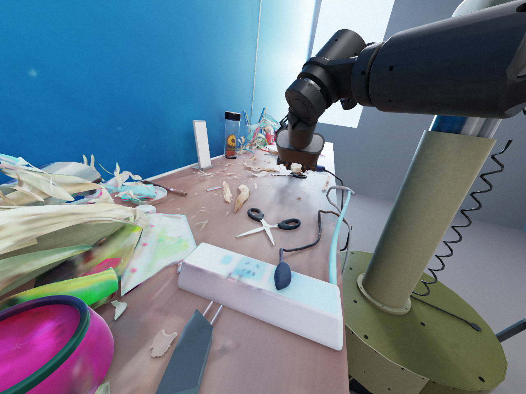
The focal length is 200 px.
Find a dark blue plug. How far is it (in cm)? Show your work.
Location: (284, 273)
Endpoints: (280, 262), (284, 288)
Size in pixels = sqrt((284 - 280)^2 + (288 - 262)^2) = 26 px
Actual size ≈ 2.9 cm
Depth = focal length * actual size / size in pixels = 200 * 2.9 / 26 = 22.3 cm
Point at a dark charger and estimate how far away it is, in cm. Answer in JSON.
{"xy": [176, 378], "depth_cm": 15.1}
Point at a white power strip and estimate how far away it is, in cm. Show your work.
Location: (234, 288)
Endpoints: (185, 258), (342, 320)
Size in pixels = sqrt((342 - 185)^2 + (320 - 258)^2) = 169 px
Actual size ≈ 18.4 cm
Depth = focal length * actual size / size in pixels = 200 * 18.4 / 169 = 21.8 cm
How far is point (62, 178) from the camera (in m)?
0.27
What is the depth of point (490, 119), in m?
0.50
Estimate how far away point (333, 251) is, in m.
0.28
